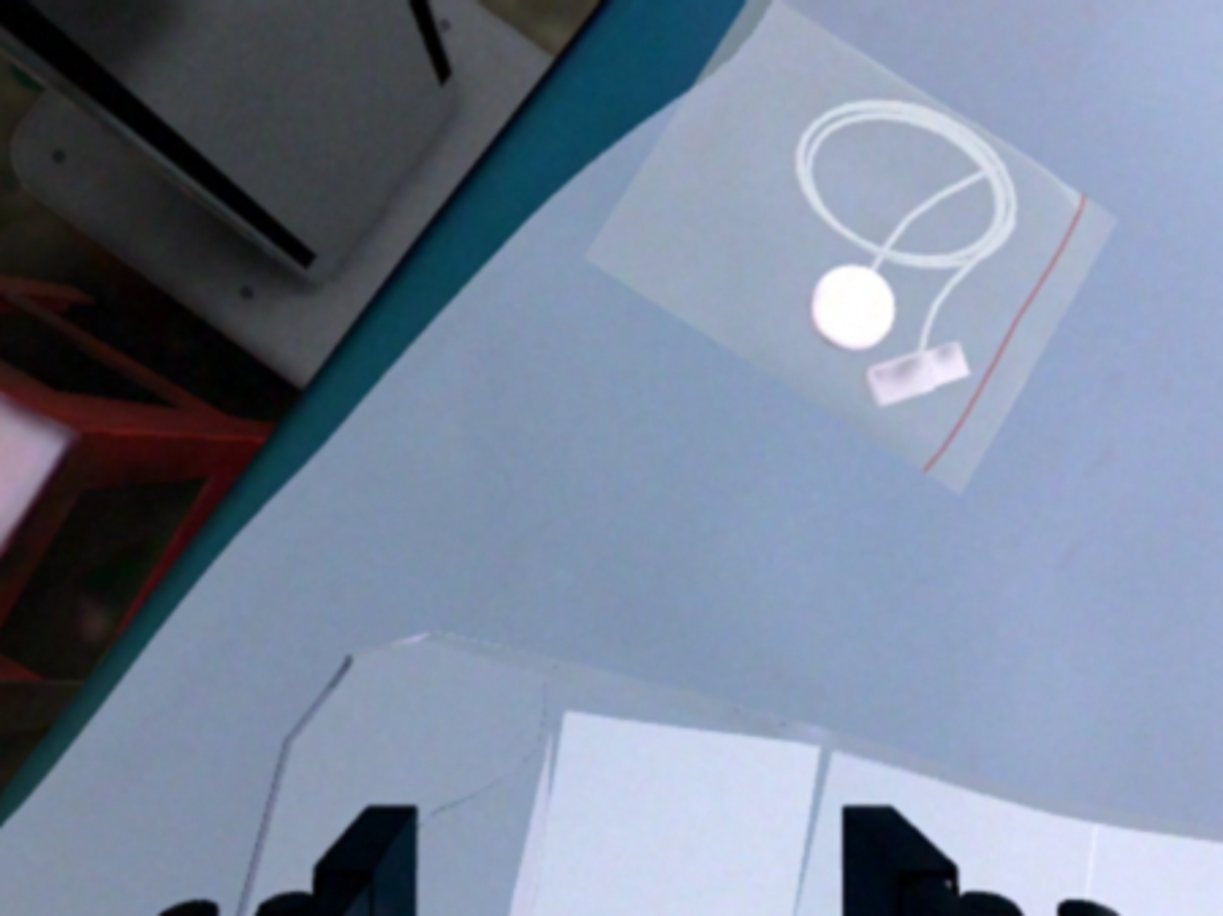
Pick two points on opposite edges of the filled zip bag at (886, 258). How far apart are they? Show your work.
Real size: about 14.8 cm
Edges: (670, 122), (1040, 355)
Size in the image = sqrt((1040 - 670)^2 + (355 - 122)^2) = 437 px
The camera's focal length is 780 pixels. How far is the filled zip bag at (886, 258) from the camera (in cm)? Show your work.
Distance from the camera = focal length * real size / size in the image = 780 * 14.8 / 437 = 26.4 cm
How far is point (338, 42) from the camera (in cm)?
51.7
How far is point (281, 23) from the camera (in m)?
0.462
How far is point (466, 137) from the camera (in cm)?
72.2
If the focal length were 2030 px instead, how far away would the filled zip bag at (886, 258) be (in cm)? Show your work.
Distance from the camera = focal length * real size / size in the image = 2030 * 14.8 / 437 = 68.8 cm
